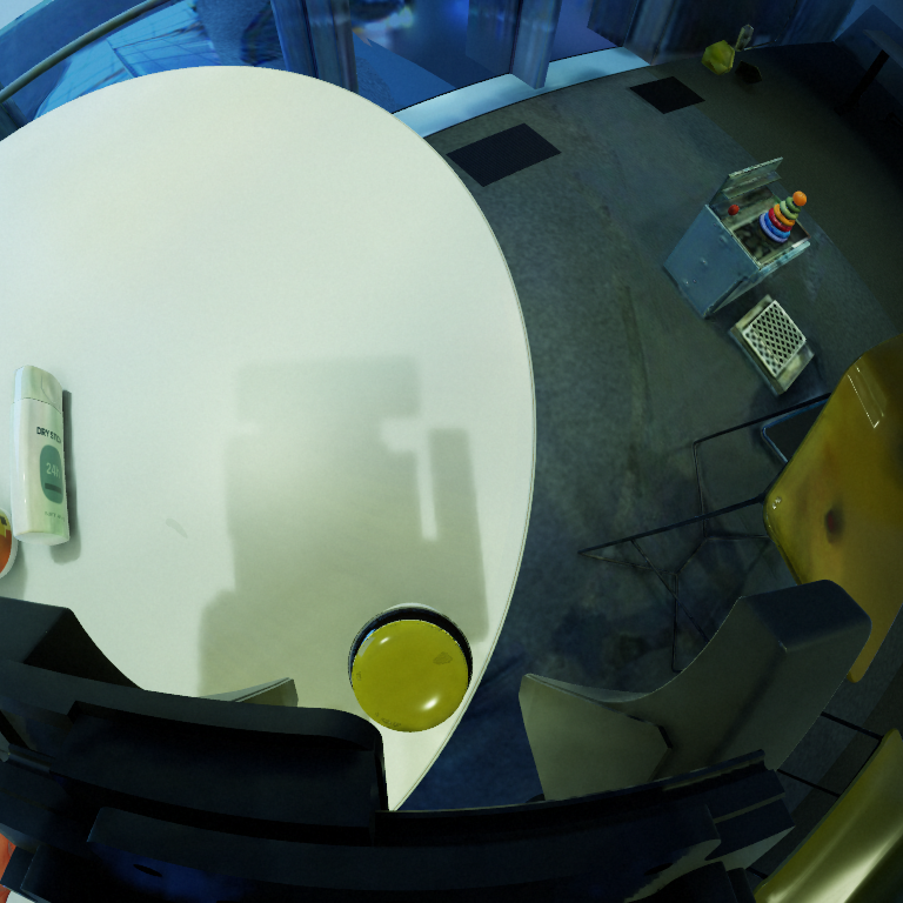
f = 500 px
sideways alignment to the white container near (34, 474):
9.2 inches left
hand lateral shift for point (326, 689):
1.7 inches left
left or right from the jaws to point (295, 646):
left
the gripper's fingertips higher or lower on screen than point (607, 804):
higher
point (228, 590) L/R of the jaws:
left
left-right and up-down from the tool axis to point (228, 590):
4.1 inches left and 2.1 inches down
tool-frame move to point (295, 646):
2.4 inches left, 2.9 inches down and 3.5 inches forward
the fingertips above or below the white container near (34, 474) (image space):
below
